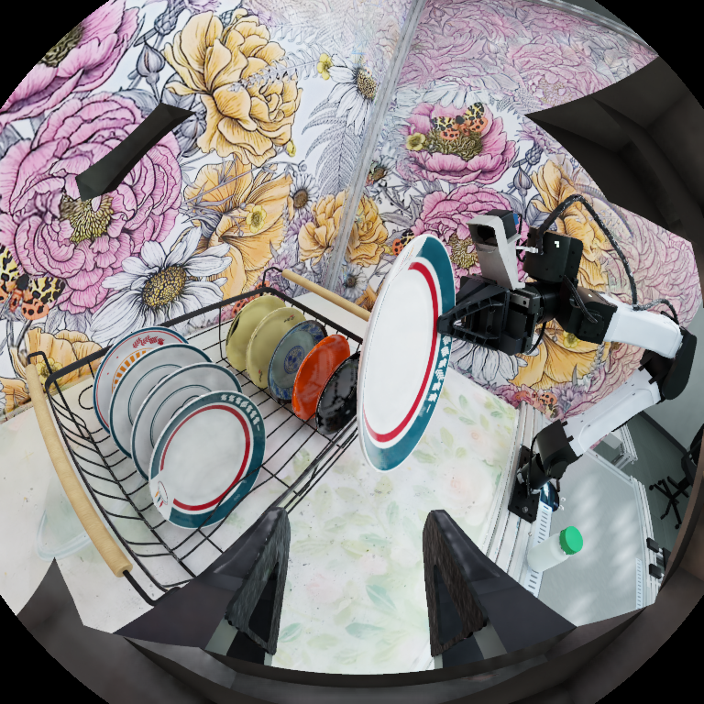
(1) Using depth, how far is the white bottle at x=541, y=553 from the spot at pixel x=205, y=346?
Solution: 75.1 cm
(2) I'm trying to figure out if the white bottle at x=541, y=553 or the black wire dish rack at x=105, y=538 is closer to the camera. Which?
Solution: the black wire dish rack
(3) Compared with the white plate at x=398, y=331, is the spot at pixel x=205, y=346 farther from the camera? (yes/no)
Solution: yes
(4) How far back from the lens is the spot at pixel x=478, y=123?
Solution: 55.1 cm
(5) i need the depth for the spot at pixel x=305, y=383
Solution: 46.4 cm
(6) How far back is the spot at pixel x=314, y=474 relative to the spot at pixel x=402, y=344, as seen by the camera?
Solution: 10.5 cm
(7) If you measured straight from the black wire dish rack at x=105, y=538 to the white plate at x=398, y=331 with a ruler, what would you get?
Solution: 25.5 cm
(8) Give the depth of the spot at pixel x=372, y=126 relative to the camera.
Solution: 68.3 cm
